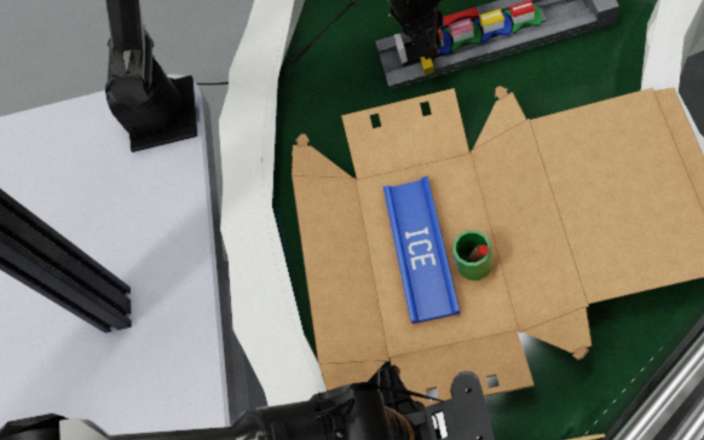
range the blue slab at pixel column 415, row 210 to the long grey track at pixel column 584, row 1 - 404 millimeters
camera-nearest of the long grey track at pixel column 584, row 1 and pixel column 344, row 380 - pixel column 344, row 380
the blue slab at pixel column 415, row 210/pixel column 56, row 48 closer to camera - the blue slab at pixel column 415, row 210
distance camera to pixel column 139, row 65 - 1102 millimeters
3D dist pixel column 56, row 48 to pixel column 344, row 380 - 1821 millimeters
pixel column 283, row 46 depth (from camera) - 1211 millimeters
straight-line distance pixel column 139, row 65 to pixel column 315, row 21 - 299 millimeters
